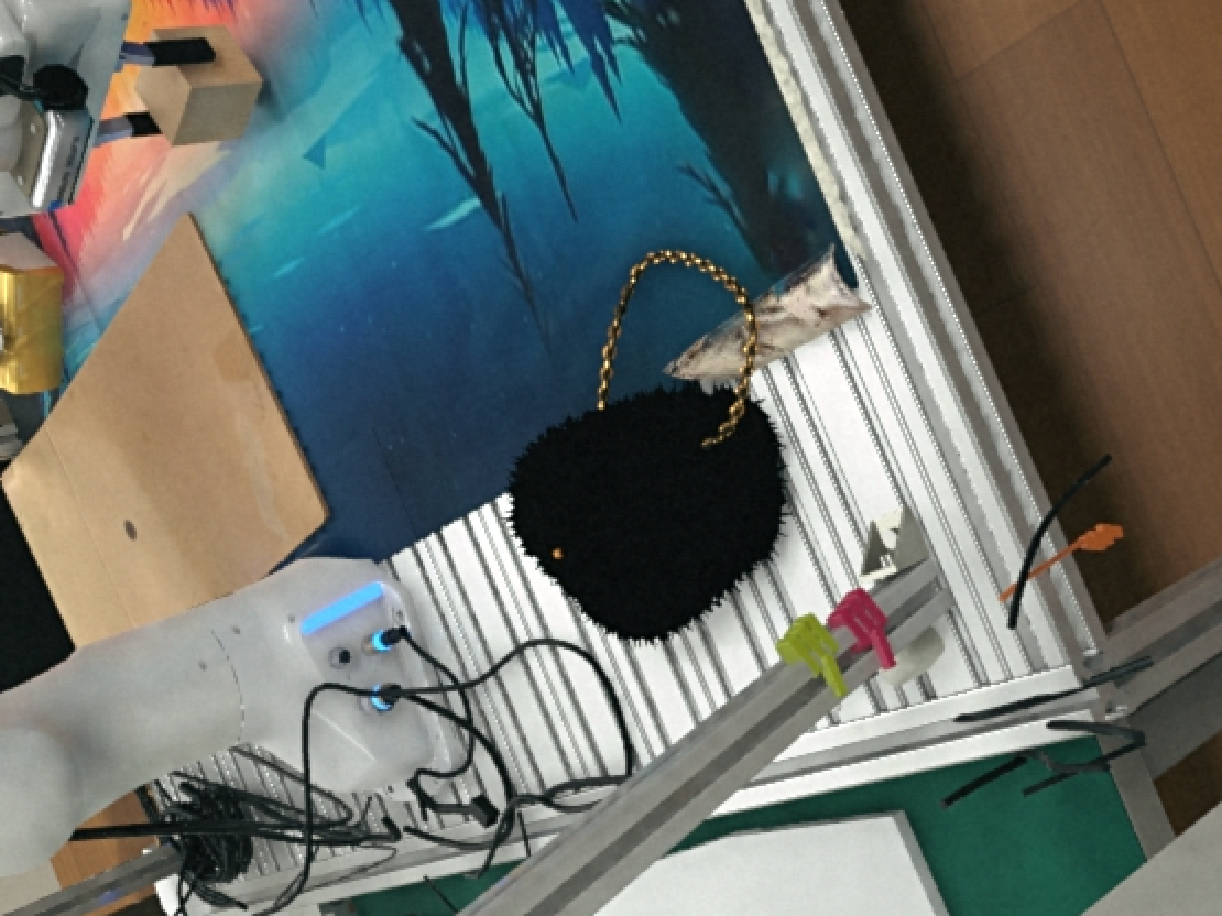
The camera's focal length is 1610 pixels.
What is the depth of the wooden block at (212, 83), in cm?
123.0
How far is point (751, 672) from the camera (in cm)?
100.8
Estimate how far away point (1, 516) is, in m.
2.191
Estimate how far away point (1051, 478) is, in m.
1.775
